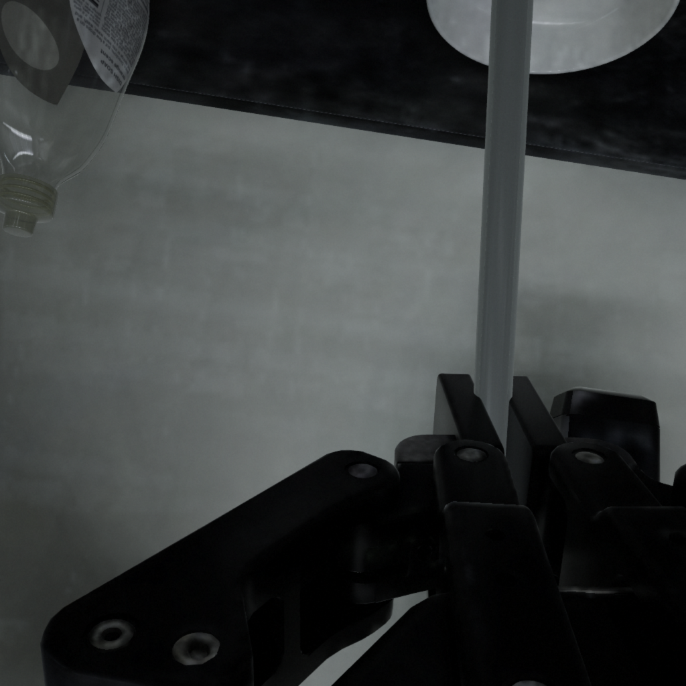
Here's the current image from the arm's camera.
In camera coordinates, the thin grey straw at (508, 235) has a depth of 14.8 cm.
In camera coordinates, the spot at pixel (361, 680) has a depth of 8.2 cm.
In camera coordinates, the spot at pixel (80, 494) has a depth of 43.2 cm.
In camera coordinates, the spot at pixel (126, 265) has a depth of 46.5 cm.
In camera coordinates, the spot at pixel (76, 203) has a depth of 47.2 cm.
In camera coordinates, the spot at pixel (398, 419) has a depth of 45.5 cm.
